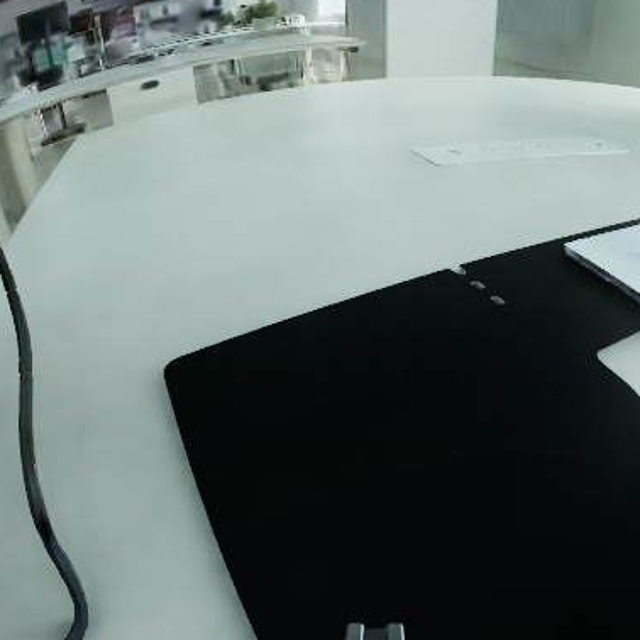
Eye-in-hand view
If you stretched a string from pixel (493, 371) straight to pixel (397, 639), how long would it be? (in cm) about 15.3 cm
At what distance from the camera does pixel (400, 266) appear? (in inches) about 12.5 in
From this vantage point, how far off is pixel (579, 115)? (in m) about 0.714 m
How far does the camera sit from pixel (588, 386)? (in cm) about 20.8 cm
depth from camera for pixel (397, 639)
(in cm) about 9.5 cm
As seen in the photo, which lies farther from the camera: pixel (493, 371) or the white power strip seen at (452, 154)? the white power strip seen at (452, 154)
